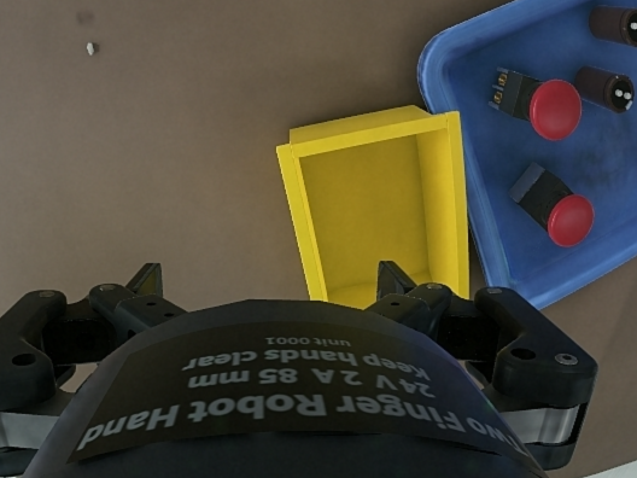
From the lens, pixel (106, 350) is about 128 mm away.
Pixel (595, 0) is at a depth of 304 mm.
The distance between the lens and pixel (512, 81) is 301 mm.
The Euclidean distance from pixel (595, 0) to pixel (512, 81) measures 120 mm.
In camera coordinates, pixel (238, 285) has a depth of 396 mm.
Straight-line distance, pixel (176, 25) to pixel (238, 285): 216 mm.
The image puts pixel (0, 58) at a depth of 287 mm.
